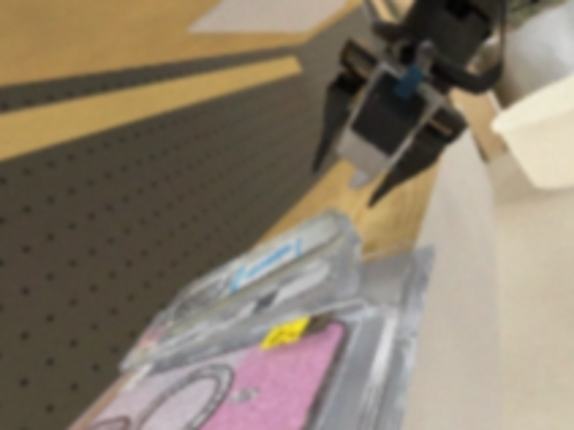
- Distance (the clear pack at (205, 303), point (390, 322)): 17.4 centimetres.
- the clear pack at (205, 303) range from camera: 30.4 centimetres.
- point (412, 311) camera range: 21.5 centimetres.
- line length point (455, 14) to point (439, 20): 1.4 centimetres.
- distance point (384, 355) to point (412, 311): 8.0 centimetres.
- estimated depth of point (384, 355): 14.3 centimetres.
- distance point (485, 6) to point (398, 104): 10.5 centimetres.
- point (455, 14) camera range: 27.4 centimetres.
